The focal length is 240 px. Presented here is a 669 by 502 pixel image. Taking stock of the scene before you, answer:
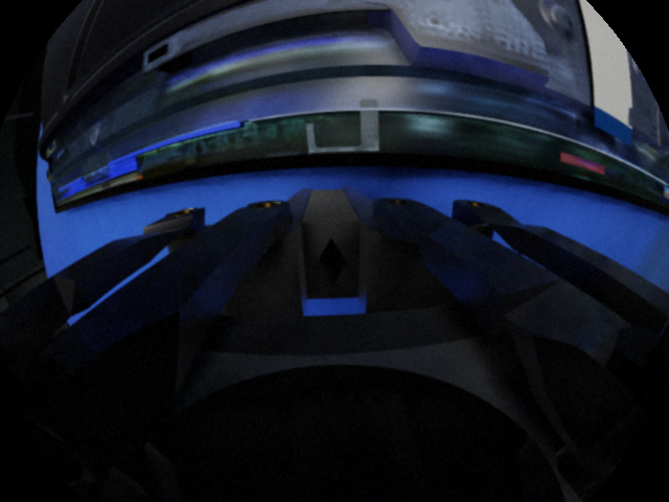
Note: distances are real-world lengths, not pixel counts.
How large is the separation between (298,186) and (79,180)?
7.81 inches

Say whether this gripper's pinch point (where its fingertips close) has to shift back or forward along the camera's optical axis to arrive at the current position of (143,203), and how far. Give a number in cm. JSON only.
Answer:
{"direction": "forward", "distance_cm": 2.7}

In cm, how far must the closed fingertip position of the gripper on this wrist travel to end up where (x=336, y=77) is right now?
5.9

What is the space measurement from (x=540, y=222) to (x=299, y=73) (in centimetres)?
14.2

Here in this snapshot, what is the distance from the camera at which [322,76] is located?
0.263 ft

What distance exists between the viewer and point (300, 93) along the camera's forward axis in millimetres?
85

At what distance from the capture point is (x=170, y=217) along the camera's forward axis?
0.043m

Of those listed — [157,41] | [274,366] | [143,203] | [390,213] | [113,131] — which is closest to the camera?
[274,366]

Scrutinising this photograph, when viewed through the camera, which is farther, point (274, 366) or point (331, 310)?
point (331, 310)

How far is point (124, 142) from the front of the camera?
103 mm

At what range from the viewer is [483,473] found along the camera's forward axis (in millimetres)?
11

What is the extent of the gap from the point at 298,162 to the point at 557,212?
0.144 metres

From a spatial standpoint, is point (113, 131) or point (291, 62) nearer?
point (291, 62)

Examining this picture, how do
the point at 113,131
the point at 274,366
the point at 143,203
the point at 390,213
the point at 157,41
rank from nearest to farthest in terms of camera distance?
1. the point at 274,366
2. the point at 390,213
3. the point at 157,41
4. the point at 113,131
5. the point at 143,203

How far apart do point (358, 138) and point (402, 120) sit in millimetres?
20

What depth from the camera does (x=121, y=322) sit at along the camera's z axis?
1.2cm

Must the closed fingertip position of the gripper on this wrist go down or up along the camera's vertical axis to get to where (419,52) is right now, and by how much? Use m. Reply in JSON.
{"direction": "up", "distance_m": 0.048}

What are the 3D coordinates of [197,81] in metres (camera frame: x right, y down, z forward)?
(-0.064, -0.079, 0.082)

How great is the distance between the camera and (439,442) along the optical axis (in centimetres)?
1.5

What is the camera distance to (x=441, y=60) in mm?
61

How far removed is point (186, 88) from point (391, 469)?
0.140 m

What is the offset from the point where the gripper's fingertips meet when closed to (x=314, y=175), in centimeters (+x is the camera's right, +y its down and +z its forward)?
(-0.7, -2.0, 0.5)

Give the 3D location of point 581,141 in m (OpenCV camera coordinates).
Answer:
(0.122, -0.054, 0.067)

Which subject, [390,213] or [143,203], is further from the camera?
[143,203]

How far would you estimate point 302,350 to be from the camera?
0.018 meters

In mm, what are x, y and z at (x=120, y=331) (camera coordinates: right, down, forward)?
(-14, 5, 11)
